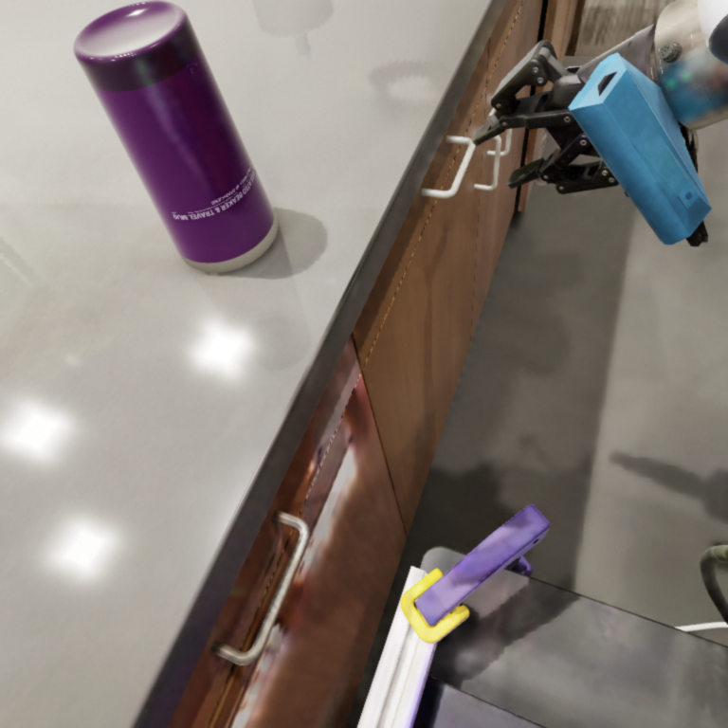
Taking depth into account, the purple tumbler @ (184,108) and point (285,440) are 209 millimetres apart.
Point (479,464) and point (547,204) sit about 932 millimetres from each other.
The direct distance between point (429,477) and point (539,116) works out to 930 millimetres.
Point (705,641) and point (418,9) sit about 647 millimetres from each other.
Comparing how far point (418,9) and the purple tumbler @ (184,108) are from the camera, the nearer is the purple tumbler @ (184,108).
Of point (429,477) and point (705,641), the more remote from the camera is point (429,477).
